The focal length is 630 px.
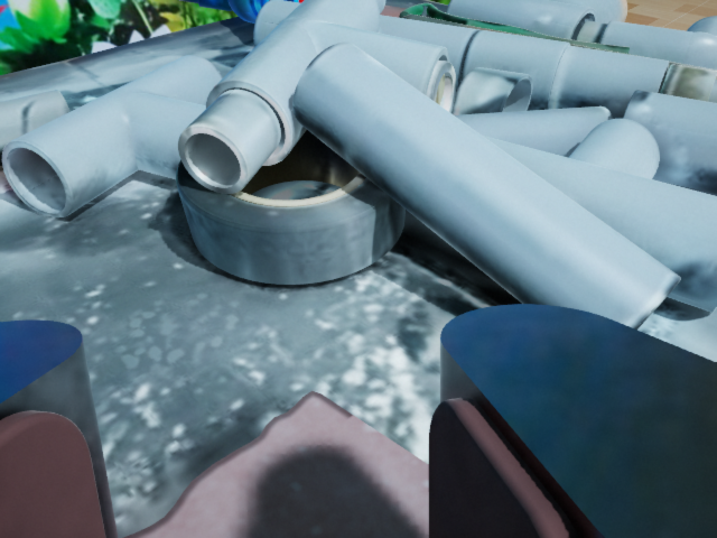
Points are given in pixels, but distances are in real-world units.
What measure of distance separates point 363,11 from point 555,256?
0.120m

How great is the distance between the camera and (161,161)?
0.656 feet

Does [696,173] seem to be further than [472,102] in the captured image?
No

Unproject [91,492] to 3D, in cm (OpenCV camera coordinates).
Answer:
(-2.8, 2.4, 6.6)

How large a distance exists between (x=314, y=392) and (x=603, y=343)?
0.080 metres

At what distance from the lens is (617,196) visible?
15.3 cm

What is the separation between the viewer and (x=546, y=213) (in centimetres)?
13.6

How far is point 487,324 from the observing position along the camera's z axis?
71 mm

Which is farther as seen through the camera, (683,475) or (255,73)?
(255,73)

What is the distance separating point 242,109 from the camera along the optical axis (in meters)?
0.159

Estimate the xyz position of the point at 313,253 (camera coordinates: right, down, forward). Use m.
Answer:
(-0.011, -0.004, 0.159)

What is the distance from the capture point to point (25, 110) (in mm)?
215

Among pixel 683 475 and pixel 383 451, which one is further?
pixel 383 451

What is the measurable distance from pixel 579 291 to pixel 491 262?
21 mm

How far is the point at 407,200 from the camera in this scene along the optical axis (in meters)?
0.152

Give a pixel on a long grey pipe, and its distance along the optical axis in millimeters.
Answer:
[455, 203], 143 millimeters

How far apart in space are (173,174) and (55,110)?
0.055m

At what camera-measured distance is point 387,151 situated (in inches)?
5.91

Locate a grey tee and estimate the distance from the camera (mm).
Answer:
(33, 164), 199 mm
